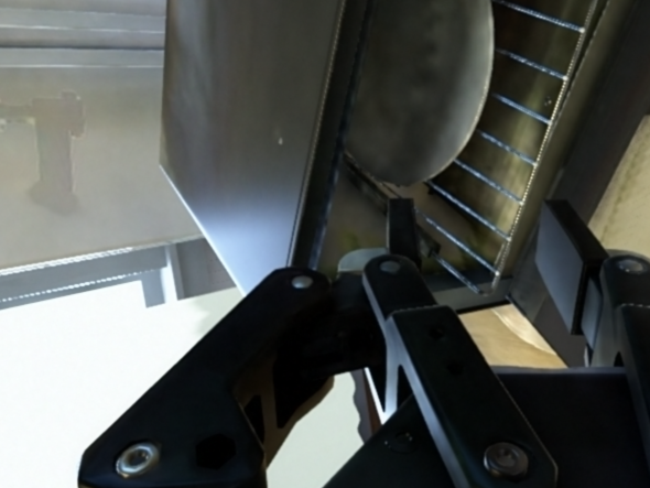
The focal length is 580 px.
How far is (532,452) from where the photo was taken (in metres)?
0.07

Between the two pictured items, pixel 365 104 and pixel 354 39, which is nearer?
pixel 354 39

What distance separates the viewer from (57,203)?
3.889 feet

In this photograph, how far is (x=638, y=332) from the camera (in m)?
0.09

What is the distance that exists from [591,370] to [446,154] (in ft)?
0.83

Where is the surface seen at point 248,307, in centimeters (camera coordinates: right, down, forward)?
(-1.3, 1.2, 11.3)

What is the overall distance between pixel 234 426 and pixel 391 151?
324mm

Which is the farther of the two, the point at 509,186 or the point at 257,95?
the point at 509,186

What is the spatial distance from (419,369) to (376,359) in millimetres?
39

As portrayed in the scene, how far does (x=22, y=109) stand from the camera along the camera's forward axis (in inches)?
45.37

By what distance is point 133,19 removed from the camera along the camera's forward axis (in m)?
1.19

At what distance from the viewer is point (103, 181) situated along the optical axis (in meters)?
1.22

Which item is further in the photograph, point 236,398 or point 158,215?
point 158,215

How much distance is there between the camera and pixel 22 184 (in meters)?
1.16

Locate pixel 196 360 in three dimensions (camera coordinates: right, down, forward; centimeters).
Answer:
(-2.0, 1.9, 10.0)

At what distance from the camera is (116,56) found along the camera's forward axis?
1174 millimetres

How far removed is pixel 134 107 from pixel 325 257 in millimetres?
1006
